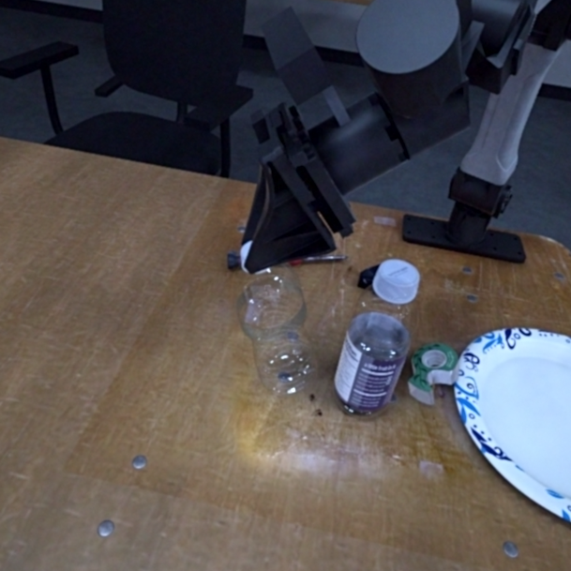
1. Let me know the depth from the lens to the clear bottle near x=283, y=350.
47.3 cm.
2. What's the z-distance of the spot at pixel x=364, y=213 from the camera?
84.5 cm.
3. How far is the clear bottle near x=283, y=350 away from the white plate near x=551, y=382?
36.2 cm.
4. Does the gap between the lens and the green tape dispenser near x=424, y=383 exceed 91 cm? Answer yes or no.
No.
